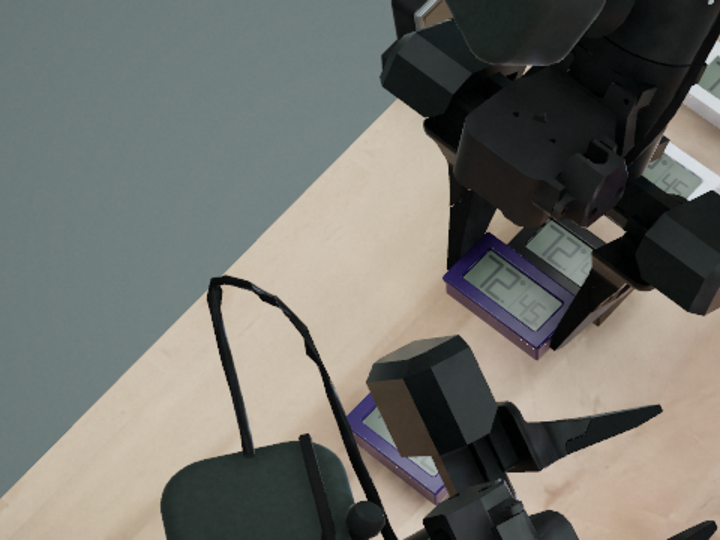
Operator: Tell me the distance between the camera and pixel (x=212, y=539). Write numbers in words.
Robot: four feet
Operator: How much distance separates the camera from the dark purple box at pixel (x=494, y=278)? Write numbers in words.
Robot: five feet
Operator: Report the depth value at pixel (x=650, y=83). Write numbers in words.
Robot: five feet
Operator: What depth does the camera see pixel (x=555, y=8) at? Write numbers in words.
Robot: four feet
Operator: What is the depth value of pixel (x=447, y=377)? Write numbers in words.
Robot: four feet
Operator: Checking: how far is pixel (x=485, y=483) from my camera right now? Write numbers in words.
Robot: four feet
Operator: If I'm looking through this camera, how far away is pixel (x=338, y=408)? Write numbers in words.
Robot: four feet
